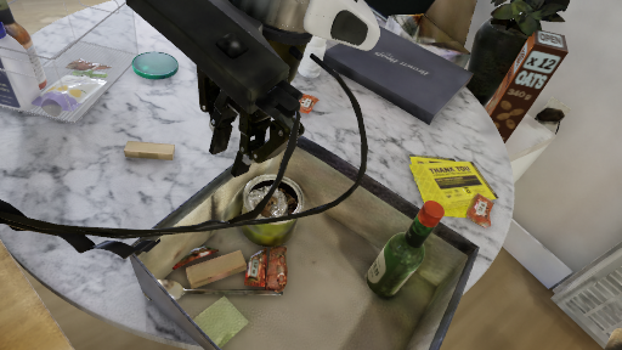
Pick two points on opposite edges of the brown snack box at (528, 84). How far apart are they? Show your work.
True span ≈ 9.4 cm
Edge pixels: (509, 71), (540, 93)
Span in pixels = √((540 − 509)² + (93 − 71)²) = 38 px
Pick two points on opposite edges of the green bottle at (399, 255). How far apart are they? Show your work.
True span ≈ 4.7 cm
Edge pixels: (385, 244), (416, 268)
Span in pixels = √((416 − 385)² + (268 − 244)²) = 39 px
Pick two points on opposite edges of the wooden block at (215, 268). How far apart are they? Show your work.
True span ≈ 7.3 cm
Edge pixels: (188, 278), (243, 260)
Span in pixels = √((243 − 188)² + (278 − 260)²) = 58 px
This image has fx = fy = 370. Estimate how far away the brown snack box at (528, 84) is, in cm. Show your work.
Distance from the camera = focal length × true span ÷ span in pixels = 370 × 9.4 ÷ 38 = 91.5 cm
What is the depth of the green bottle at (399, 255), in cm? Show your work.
Distance from the camera = focal length × true span ÷ span in pixels = 370 × 4.7 ÷ 39 = 44.6 cm
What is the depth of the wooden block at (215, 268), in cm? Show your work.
Distance from the camera = focal length × true span ÷ span in pixels = 370 × 7.3 ÷ 58 = 46.6 cm
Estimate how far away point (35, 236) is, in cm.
48.6
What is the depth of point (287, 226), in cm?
51.1
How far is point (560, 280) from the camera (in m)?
1.459
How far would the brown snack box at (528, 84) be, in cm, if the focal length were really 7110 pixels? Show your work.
Distance from the camera = focal length × true span ÷ span in pixels = 7110 × 9.4 ÷ 38 = 1758.8 cm
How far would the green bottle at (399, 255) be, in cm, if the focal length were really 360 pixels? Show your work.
Distance from the camera = focal length × true span ÷ span in pixels = 360 × 4.7 ÷ 39 = 43.4 cm
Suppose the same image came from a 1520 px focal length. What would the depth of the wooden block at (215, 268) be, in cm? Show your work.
Distance from the camera = focal length × true span ÷ span in pixels = 1520 × 7.3 ÷ 58 = 191.3 cm
